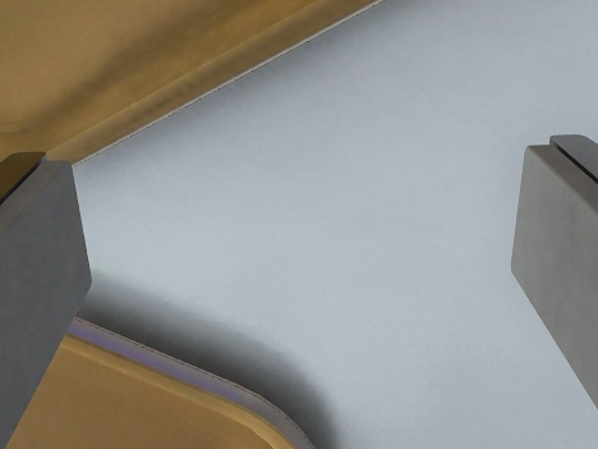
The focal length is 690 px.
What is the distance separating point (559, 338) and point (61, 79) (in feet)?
0.416

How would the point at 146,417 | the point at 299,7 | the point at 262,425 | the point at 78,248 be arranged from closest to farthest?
the point at 78,248 < the point at 299,7 < the point at 262,425 < the point at 146,417

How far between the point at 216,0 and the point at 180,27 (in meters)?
0.010

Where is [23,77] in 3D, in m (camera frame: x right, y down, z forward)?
(-0.064, -0.034, 0.162)

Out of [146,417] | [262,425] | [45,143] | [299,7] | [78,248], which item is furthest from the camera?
[146,417]

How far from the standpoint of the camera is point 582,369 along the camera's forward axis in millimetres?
69

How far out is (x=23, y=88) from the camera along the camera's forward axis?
0.536 feet

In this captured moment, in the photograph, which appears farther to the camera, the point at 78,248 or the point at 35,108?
the point at 35,108

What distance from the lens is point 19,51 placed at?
0.159 meters

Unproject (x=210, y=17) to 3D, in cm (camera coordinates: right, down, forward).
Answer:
(-1.8, -4.3, 14.5)

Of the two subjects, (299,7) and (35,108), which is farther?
(35,108)

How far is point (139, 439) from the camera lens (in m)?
0.212

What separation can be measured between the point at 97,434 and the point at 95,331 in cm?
5.1

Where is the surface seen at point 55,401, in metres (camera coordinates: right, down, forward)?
(-0.075, 0.054, 0.211)

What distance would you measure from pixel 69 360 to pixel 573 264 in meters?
0.166

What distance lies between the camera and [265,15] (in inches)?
5.25

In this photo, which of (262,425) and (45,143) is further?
(262,425)

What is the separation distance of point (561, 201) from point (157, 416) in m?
0.160

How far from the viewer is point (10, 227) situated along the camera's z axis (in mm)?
66

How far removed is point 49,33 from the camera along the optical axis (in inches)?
6.12

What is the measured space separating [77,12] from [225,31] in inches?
1.44

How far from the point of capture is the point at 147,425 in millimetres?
208

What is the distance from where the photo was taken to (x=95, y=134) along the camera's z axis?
0.490ft
